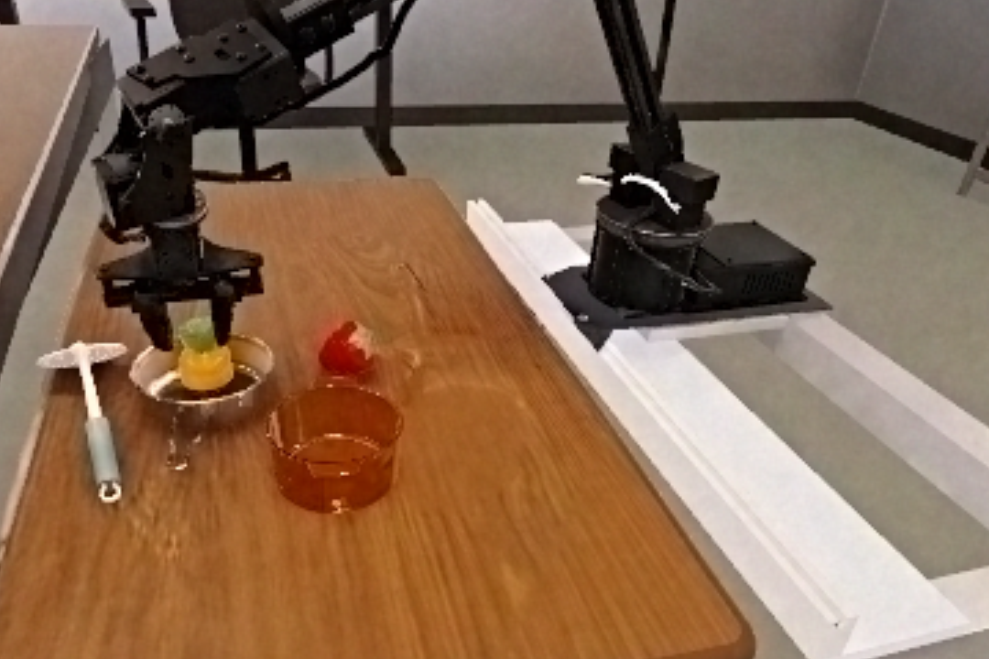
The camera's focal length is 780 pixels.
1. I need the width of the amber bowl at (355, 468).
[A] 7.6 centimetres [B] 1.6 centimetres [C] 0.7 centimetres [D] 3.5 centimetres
[A]
